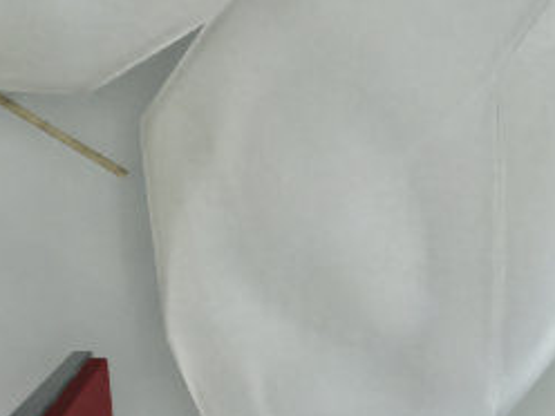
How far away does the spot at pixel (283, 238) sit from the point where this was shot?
Around 13.0 centimetres.
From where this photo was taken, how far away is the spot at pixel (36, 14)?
Around 13.5 centimetres.
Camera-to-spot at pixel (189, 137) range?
Around 13.9 centimetres.
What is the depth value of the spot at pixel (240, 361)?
Around 13.7 centimetres.
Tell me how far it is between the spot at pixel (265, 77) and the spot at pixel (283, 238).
Around 2.6 centimetres.
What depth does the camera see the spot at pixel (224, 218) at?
Around 13.7 centimetres.
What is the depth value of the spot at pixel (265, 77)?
Around 13.0 centimetres.
